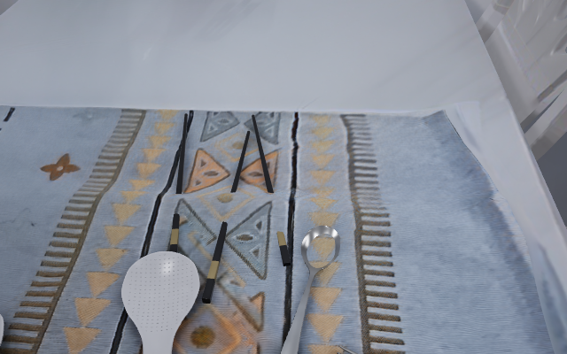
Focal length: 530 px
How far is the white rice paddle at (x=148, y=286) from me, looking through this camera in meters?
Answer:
0.441 m
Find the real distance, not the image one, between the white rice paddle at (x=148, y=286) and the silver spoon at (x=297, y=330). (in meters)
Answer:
0.132 m
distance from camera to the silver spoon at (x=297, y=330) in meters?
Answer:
0.403 m
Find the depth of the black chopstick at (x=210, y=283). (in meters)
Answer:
0.441 m
